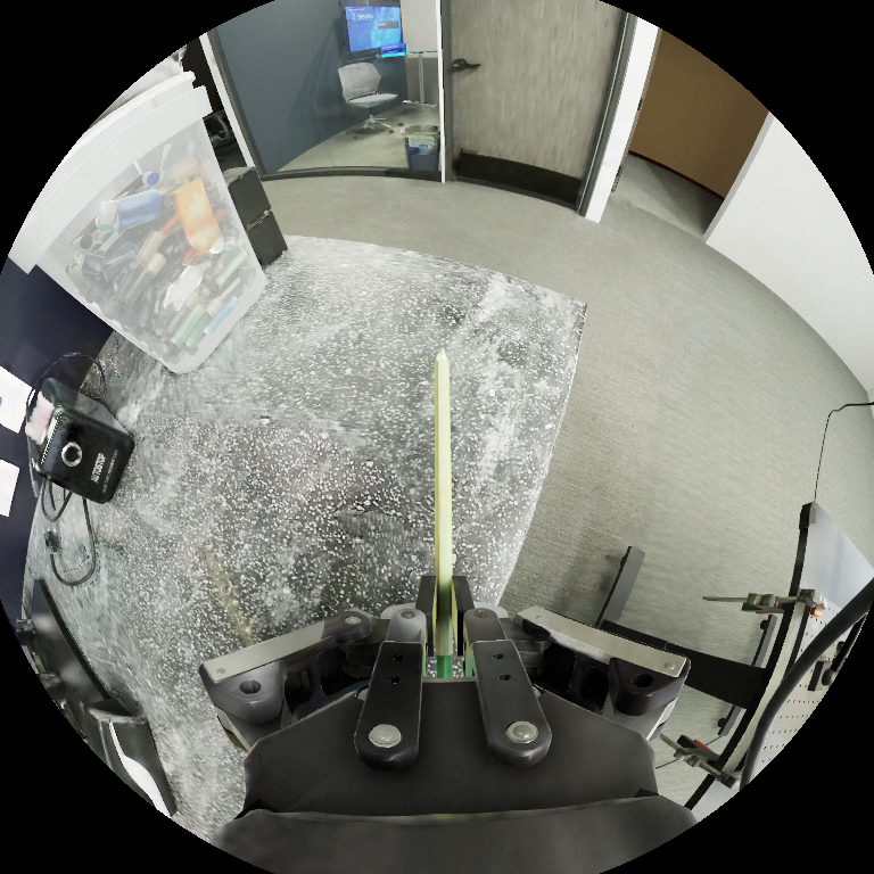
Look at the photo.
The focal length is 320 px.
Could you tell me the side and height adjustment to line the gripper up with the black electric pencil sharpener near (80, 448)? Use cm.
Jog 32.4 cm left and 6.5 cm up.
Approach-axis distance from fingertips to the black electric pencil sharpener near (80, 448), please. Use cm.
Still 1.6 cm.
